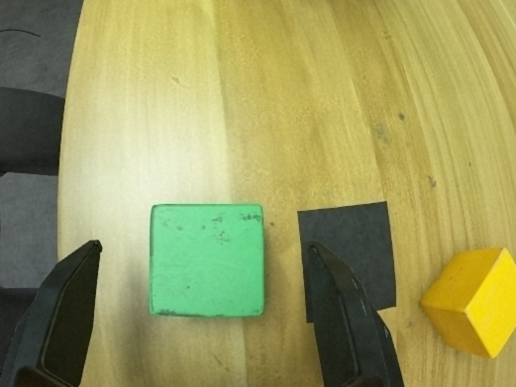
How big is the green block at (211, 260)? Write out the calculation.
Real size: about 3.9 cm
Endpoints: (149, 260), (264, 260)
Size in the image = 264 - 149 = 115 px
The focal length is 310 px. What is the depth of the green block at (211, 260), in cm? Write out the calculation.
Distance from the camera = focal length * real size / size in the image = 310 * 3.9 / 115 = 10.5 cm
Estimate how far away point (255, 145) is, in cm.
15.7
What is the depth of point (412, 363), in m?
0.12
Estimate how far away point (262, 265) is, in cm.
10.2
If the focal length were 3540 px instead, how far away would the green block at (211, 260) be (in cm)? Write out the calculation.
Distance from the camera = focal length * real size / size in the image = 3540 * 3.9 / 115 = 120.1 cm
